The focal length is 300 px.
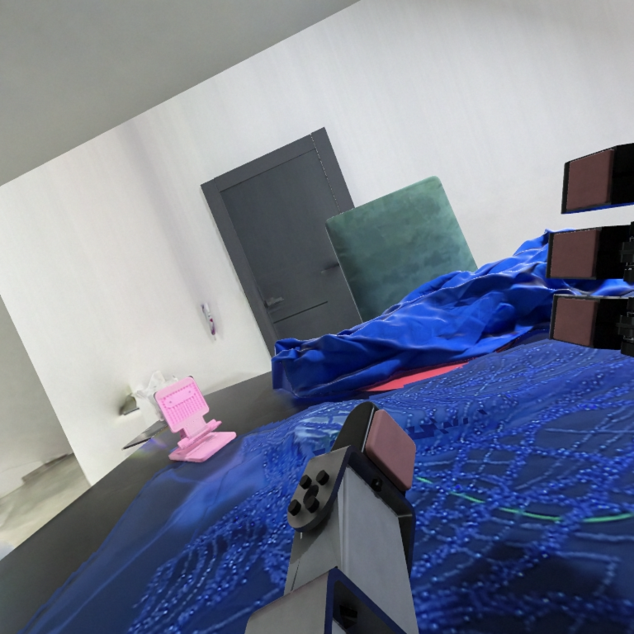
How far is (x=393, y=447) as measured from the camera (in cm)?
10.5

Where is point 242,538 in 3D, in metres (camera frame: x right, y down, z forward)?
(-0.062, 0.185, 0.247)

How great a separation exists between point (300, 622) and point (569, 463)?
0.23 meters

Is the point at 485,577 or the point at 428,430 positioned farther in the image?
the point at 428,430

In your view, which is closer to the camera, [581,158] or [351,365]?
[581,158]

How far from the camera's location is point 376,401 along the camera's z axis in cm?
30.8

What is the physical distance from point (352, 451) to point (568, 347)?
0.36 meters

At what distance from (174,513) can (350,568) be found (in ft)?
1.14

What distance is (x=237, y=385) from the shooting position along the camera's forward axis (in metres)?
0.89

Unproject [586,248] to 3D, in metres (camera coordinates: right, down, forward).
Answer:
(0.136, -0.034, 0.149)

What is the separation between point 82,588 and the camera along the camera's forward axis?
0.867 ft

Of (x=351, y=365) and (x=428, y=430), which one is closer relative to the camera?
(x=428, y=430)

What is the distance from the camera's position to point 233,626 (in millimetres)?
177

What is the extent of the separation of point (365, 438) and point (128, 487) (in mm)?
515

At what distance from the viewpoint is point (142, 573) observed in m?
0.25

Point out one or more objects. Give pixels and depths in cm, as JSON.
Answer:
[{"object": "pink phone stand", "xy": [177, 401], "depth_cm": 48.1}, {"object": "flat red panel", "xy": [399, 378], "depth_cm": 45.2}]

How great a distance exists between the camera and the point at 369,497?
0.09m

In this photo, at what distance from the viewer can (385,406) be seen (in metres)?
0.30
